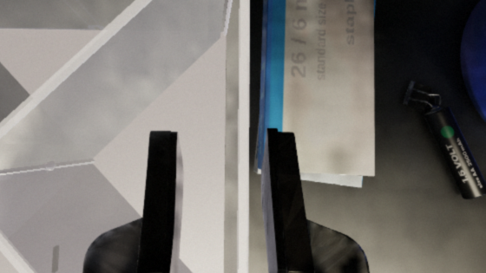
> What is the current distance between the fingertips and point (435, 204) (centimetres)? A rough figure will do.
~19 cm
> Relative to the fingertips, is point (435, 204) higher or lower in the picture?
lower
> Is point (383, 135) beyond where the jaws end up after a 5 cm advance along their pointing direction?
yes
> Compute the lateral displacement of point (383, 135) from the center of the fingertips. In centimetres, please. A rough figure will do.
right by 10 cm
